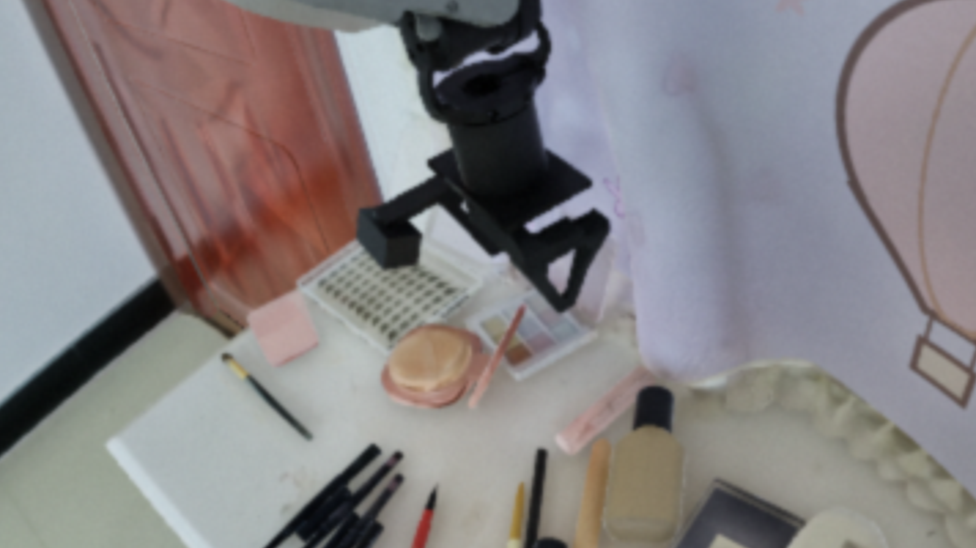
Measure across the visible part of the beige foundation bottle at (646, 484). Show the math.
Real size ≈ 4.6 cm
Endpoints: (608, 481), (682, 488)
Size in the image = √((682 − 608)² + (488 − 481)²) = 74 px
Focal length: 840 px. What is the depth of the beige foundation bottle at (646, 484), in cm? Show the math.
Depth = focal length × real size ÷ size in the image = 840 × 4.6 ÷ 74 = 52.2 cm
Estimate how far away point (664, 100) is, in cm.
42.2
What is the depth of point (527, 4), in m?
0.432
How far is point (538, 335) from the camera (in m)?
0.629
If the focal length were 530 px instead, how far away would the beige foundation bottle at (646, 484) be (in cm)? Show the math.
Depth = focal length × real size ÷ size in the image = 530 × 4.6 ÷ 74 = 32.9 cm
